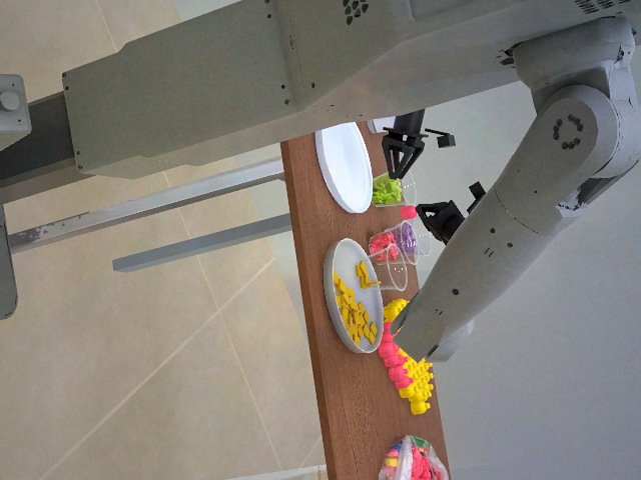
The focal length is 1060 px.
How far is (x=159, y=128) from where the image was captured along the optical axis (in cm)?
158.1

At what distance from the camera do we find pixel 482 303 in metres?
1.509

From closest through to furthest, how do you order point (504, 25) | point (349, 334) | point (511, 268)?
point (504, 25), point (511, 268), point (349, 334)

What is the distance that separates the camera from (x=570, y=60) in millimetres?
1332

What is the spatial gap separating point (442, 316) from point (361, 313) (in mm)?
598

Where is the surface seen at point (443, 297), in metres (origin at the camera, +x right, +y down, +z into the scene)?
(0.176, 0.083, 1.519)

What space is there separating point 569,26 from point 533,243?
0.294m

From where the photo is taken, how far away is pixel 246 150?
5.491 ft

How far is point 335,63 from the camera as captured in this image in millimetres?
1374

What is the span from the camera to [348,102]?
1.490 metres

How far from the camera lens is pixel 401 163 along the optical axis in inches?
85.03

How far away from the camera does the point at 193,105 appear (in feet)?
5.107

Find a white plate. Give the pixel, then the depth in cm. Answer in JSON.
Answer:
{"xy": [354, 183], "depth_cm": 226.5}

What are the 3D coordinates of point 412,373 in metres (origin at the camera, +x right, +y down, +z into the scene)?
(0.196, 0.286, 2.265)

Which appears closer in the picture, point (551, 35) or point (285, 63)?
point (551, 35)

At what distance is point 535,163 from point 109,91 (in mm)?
661

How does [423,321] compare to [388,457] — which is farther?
[388,457]

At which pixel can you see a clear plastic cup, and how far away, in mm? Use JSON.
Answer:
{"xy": [389, 276], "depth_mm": 2110}

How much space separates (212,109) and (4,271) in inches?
27.08
